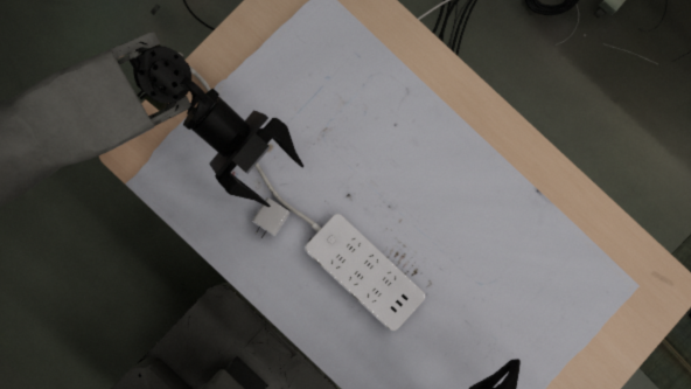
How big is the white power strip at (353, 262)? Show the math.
Real span ≈ 22.7 cm
Edge pixels: (313, 224), (410, 315)
Apparent span = √((410 − 313)² + (315 − 224)²) = 133 px
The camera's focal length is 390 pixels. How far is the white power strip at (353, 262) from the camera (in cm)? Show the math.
Depth = focal length × real span ÷ apparent span = 390 × 22.7 ÷ 133 = 66.6 cm
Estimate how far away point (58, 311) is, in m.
1.339
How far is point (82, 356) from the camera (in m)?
1.335
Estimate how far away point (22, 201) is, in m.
1.351
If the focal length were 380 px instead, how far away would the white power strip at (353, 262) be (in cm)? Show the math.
Depth = focal length × real span ÷ apparent span = 380 × 22.7 ÷ 133 = 64.9 cm
